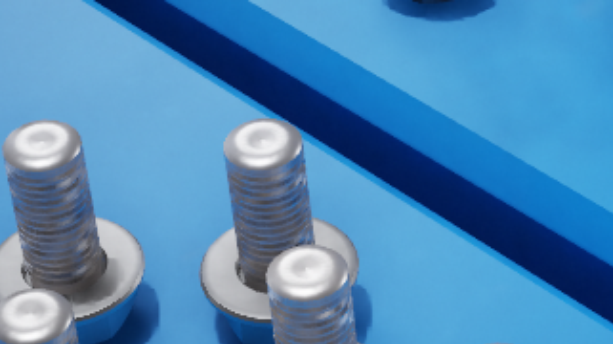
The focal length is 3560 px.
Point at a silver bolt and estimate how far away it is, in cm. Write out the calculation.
Location: (44, 218)
Endpoints: (37, 120), (69, 294)
Span in the image = √((69 − 37)² + (294 − 120)²) = 177 px
Real span ≈ 3.8 cm
Depth = focal length × real span ÷ span in the image = 3560 × 3.8 ÷ 177 = 76.4 cm
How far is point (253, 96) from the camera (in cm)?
82.9
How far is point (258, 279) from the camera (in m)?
0.731
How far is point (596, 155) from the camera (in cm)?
77.8
